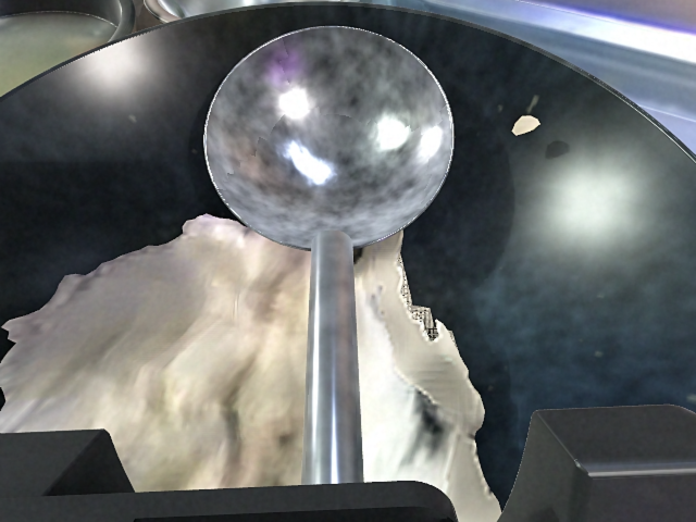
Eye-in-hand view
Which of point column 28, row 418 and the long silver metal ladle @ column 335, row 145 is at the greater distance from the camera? The long silver metal ladle @ column 335, row 145
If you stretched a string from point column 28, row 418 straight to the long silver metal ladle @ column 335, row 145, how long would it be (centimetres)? 20.2 cm
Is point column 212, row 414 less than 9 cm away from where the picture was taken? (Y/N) N
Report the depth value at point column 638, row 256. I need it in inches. 7.7 in
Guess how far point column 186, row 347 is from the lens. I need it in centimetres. 21.6 cm
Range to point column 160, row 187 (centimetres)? 26.0 cm
